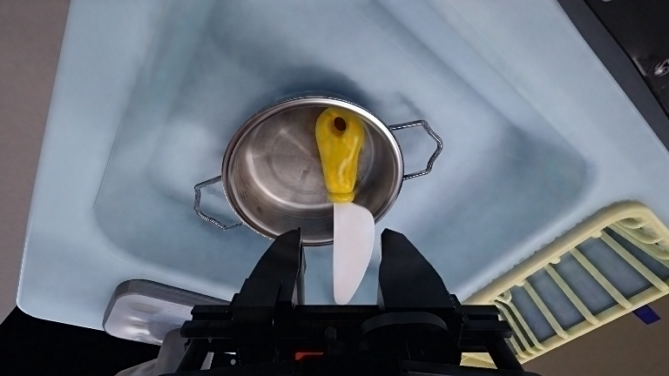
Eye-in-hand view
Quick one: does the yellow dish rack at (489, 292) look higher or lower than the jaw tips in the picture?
The yellow dish rack at (489, 292) is lower in the picture.
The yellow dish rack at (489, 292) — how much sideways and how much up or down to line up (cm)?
I'd say 9.7 cm right and 5.6 cm down.
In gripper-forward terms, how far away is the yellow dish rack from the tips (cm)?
The yellow dish rack: 3.7 cm.
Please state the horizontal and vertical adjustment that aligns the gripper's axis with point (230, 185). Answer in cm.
Move the gripper 6.1 cm left and 2.0 cm up.
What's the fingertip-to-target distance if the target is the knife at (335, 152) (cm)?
My estimate: 5.7 cm.
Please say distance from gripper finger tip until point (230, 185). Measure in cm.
About 7.2 cm from point (230, 185).
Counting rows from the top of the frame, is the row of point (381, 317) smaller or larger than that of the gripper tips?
The row number is larger for point (381, 317).
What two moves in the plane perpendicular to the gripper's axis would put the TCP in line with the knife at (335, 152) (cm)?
Move 0.3 cm left and 3.6 cm up.
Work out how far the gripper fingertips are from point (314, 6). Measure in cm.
11.6 cm in a straight line.
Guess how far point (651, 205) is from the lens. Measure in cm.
Close to 16.1 cm.
